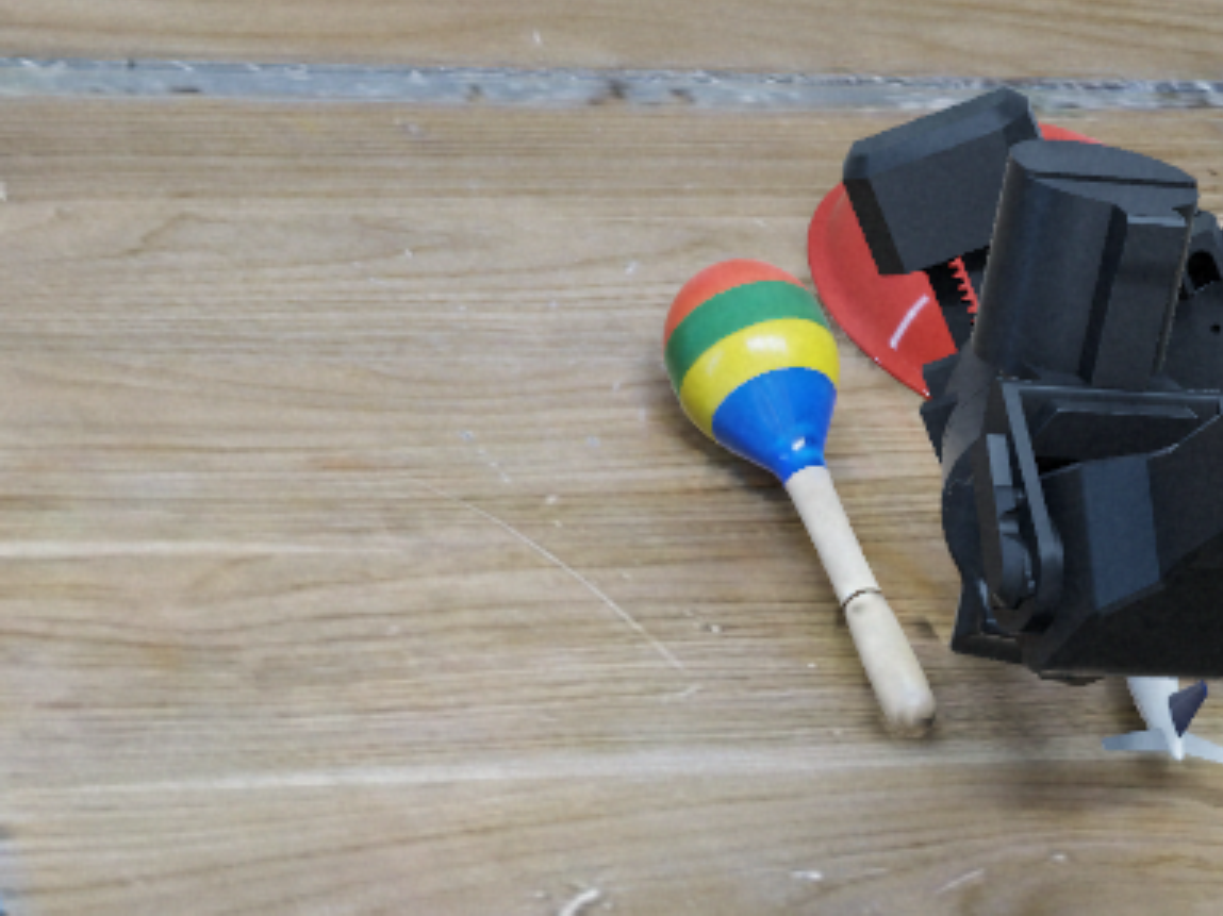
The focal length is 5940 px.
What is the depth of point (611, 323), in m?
2.053
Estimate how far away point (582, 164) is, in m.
2.124
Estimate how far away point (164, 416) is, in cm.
193.6
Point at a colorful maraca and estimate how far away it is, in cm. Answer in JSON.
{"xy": [732, 387], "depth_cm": 198.3}
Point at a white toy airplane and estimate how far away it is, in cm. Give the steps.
Position in the image: (1179, 706)
Edges: (1179, 758), (1190, 686)
Apparent span = √((1190 − 1179)² + (758 − 686)²) = 73 px
Physical span ≈ 2.4 cm
Depth = focal length × physical span / apparent span = 5940 × 2.4 / 73 = 195.3 cm
